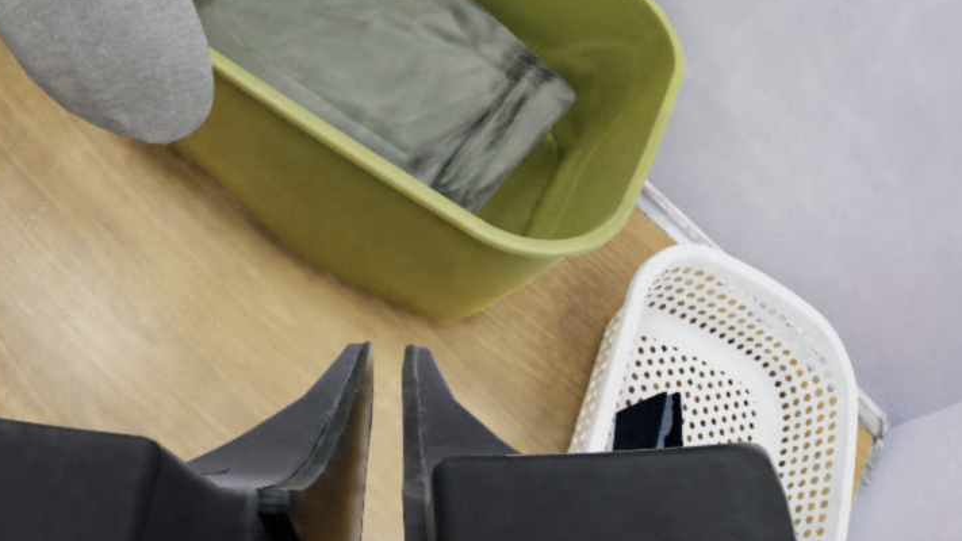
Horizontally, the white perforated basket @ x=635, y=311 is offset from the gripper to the right.
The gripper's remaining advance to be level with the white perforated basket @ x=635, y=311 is 7.4 inches.
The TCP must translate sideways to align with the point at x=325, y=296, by 2.7 inches to the left.
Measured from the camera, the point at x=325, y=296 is 19.1 inches away.
